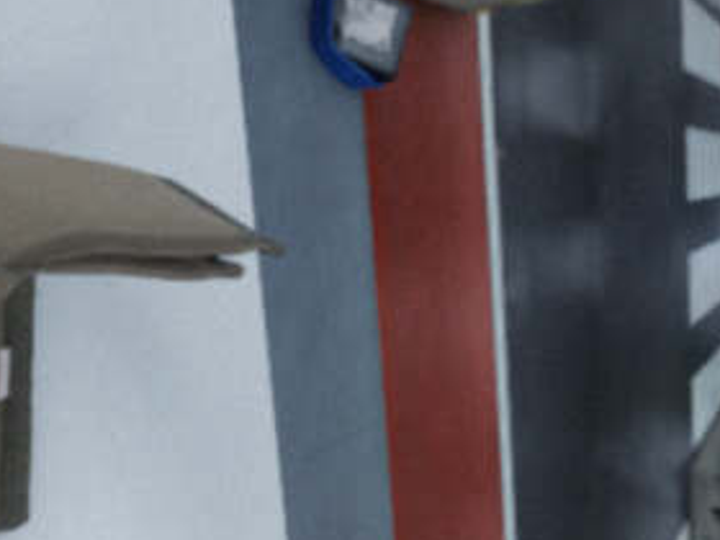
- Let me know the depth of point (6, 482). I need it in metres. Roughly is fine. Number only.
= 0.4
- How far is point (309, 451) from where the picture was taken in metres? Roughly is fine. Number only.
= 2.0
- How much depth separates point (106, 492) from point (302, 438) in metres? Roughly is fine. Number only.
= 1.5
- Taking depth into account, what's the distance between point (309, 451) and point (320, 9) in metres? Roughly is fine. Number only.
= 1.1
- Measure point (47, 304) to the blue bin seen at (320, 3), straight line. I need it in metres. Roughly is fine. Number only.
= 1.7
